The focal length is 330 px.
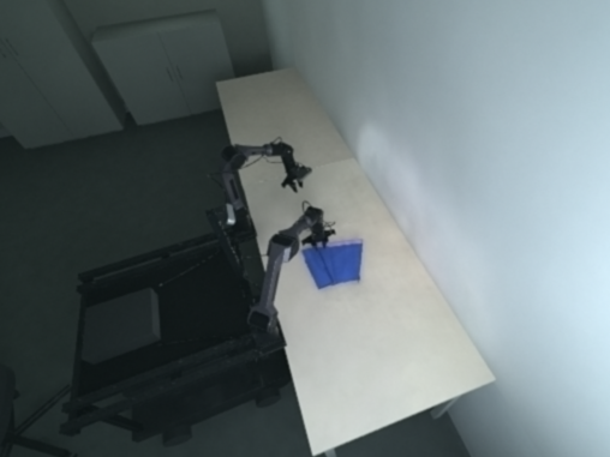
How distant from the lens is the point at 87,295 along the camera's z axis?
1.590 m

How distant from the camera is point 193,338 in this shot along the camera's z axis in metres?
1.367

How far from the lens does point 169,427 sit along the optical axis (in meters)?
1.649

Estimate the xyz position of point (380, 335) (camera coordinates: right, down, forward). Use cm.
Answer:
(30.7, 42.6, 127.7)

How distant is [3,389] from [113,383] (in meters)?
0.749

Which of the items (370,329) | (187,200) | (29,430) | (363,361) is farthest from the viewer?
(187,200)

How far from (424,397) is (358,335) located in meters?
0.324

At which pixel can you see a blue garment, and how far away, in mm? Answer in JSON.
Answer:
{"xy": [336, 270], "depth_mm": 1493}

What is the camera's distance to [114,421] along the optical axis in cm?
145.0

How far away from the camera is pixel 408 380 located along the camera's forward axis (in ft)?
3.778

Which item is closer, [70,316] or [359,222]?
[359,222]

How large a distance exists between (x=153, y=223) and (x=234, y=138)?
1.176 meters

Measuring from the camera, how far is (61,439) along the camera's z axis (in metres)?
1.888

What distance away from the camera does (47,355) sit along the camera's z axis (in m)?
2.234

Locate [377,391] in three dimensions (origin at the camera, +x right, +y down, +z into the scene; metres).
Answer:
(0.268, 0.587, 1.143)

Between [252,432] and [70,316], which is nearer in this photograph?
[252,432]

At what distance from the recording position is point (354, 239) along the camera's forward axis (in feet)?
5.288

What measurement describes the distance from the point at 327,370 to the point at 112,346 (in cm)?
83.4
